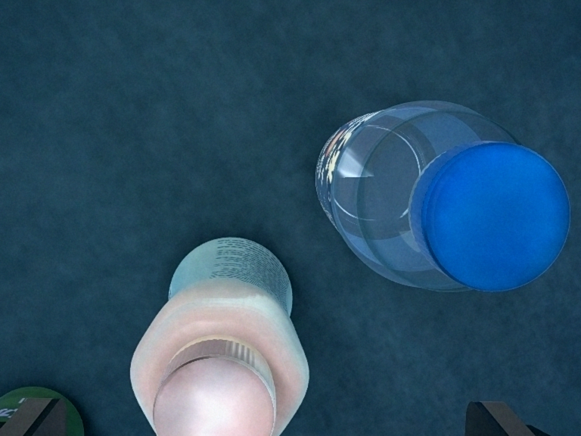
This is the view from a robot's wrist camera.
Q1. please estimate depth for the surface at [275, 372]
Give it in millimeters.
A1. 238 millimeters

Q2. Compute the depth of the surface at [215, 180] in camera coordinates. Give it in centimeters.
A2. 37.6 centimeters

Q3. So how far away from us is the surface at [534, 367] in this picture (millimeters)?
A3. 397 millimeters

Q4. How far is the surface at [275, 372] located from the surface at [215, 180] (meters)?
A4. 0.161 meters

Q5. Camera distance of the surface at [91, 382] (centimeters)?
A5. 38.6 centimeters

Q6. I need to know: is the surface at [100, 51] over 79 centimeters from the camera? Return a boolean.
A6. false

